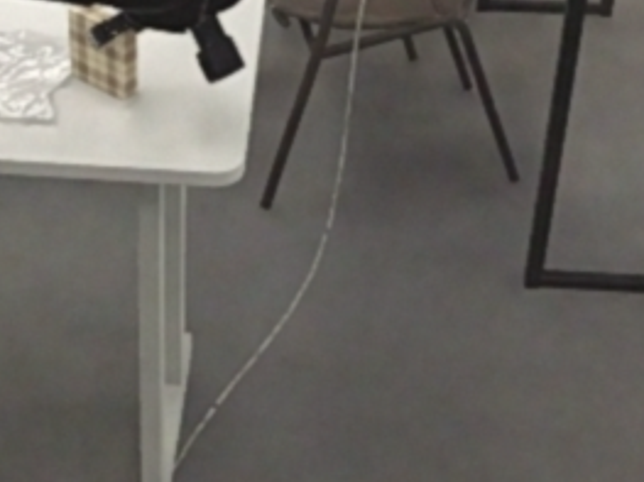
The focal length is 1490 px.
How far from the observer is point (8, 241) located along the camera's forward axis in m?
2.983

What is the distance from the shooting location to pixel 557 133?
274.3cm

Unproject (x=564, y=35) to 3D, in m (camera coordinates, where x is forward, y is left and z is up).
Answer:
(2.628, -0.419, 0.358)

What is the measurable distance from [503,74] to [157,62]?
1748 millimetres

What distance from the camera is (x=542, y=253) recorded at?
2.904 m

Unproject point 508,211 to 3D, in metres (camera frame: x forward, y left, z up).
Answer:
(3.162, -0.384, 0.063)

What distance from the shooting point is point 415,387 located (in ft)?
8.888

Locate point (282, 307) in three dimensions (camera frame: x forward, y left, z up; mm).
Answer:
(2867, 76, -125)

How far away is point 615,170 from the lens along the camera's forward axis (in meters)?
3.310

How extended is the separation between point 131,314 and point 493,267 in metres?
0.724

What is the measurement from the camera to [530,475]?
100.58 inches

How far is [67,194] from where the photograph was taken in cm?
312.5

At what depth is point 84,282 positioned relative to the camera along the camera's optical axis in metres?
2.891

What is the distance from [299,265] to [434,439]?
52.0 centimetres

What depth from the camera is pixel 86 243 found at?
299.2 centimetres
